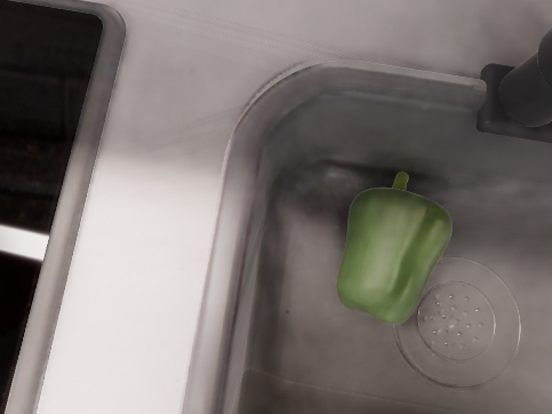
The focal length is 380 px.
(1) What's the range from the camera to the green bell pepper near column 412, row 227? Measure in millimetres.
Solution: It's about 159 mm away.
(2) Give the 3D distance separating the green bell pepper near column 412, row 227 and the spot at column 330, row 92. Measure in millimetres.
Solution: Around 63 mm.
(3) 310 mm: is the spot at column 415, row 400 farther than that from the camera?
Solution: No
